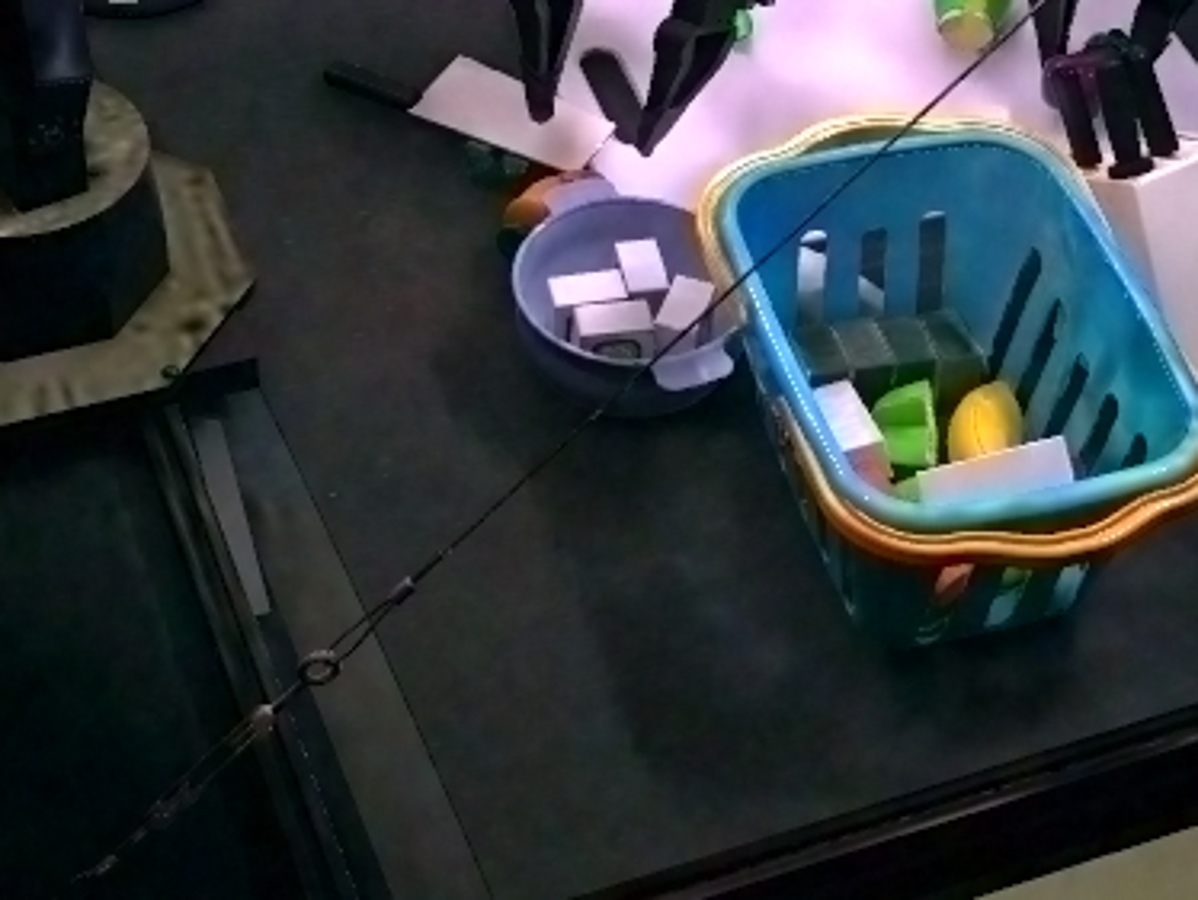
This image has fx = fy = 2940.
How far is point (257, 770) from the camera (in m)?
1.262
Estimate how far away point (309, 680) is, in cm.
104.8
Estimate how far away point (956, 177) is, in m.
1.431
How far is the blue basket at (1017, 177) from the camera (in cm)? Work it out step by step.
Actual size ≈ 20.0 cm
Edge pixels: (791, 487), (1140, 278)
Apparent size = √((1140 - 791)² + (487 - 278)²) = 407 px
Depth = focal length · actual size / apparent size = 2940 · 20.0 / 407 = 144.5 cm
